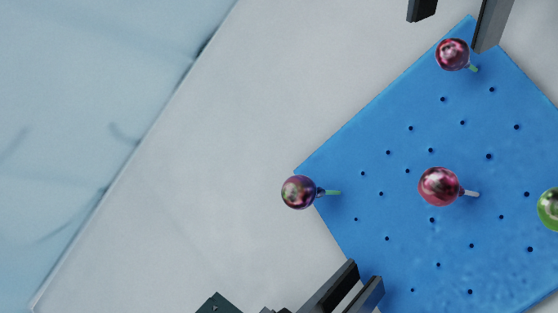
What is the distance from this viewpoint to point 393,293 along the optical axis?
0.522m

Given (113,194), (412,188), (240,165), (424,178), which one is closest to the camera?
(424,178)

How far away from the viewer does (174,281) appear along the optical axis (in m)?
0.669

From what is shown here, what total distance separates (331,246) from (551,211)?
0.703 feet

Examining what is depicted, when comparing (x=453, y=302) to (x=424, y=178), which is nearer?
(x=424, y=178)

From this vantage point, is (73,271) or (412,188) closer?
(412,188)

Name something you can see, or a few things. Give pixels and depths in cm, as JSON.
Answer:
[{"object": "purple lollipop", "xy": [305, 189], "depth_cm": 50.2}, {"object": "pink lollipop", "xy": [445, 185], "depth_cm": 44.0}]

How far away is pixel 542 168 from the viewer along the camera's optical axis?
1.548ft

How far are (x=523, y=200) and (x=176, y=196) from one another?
345 millimetres

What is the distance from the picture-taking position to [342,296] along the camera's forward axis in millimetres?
514

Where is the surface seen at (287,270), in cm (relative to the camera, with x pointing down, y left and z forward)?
(10.0, -0.8, 59.6)

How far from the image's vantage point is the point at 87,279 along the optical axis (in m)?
0.739

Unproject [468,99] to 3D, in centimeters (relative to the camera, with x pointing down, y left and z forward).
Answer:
(-4.3, -14.3, 50.9)

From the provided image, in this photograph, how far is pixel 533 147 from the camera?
478 millimetres

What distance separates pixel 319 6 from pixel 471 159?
0.209 m

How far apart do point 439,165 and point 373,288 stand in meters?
0.107

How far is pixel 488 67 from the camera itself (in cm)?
50.3

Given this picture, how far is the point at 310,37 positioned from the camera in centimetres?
61.6
